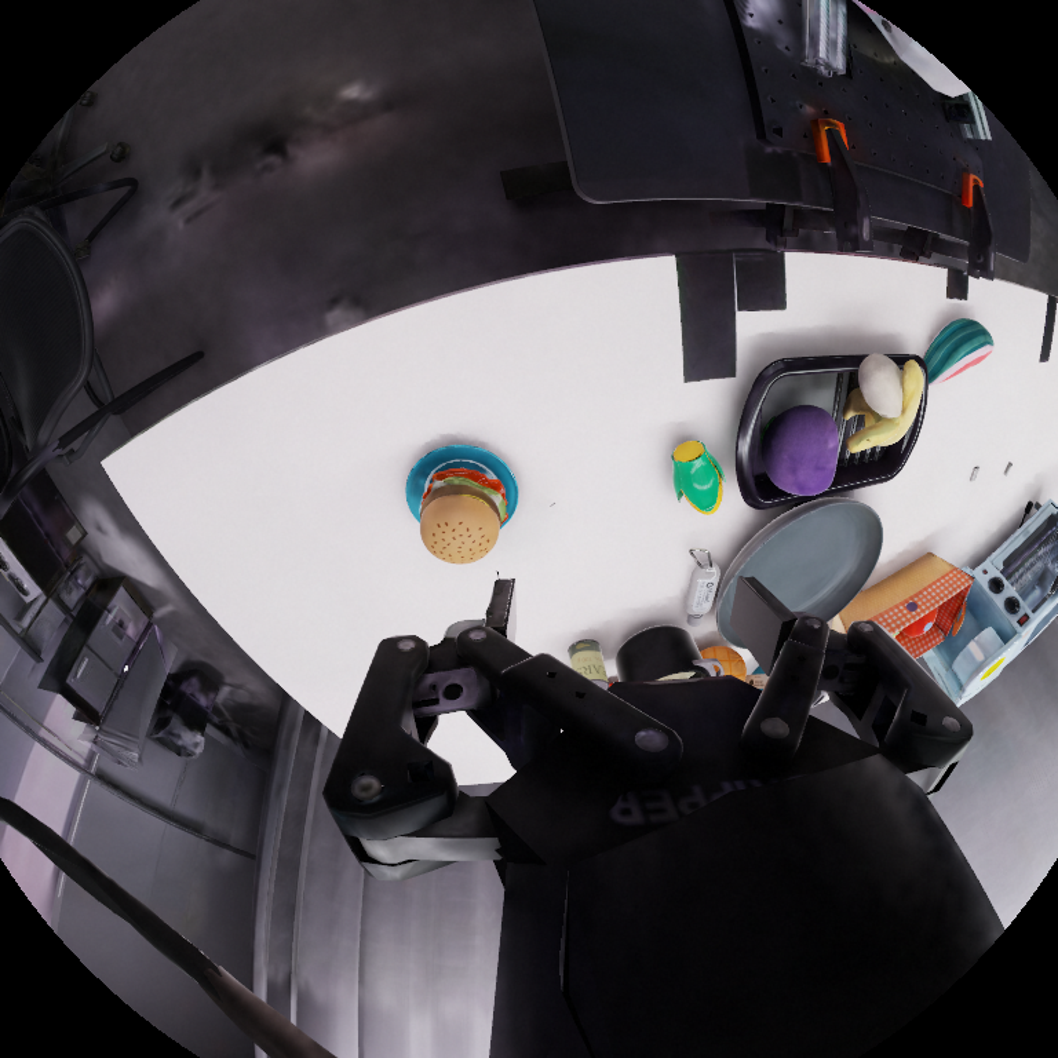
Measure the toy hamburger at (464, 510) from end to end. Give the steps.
Physical span: about 7.6 cm
Edges: (464, 468), (464, 564)
Span in the image = 564 - 468 = 96 px
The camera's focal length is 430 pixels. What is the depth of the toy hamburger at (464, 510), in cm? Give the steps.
Depth = focal length * physical span / span in the image = 430 * 7.6 / 96 = 34.0 cm
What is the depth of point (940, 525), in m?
0.461
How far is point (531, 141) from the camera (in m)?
0.694
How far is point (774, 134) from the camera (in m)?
0.170
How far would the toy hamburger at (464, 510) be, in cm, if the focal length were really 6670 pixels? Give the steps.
Depth = focal length * physical span / span in the image = 6670 * 7.6 / 96 = 528.0 cm
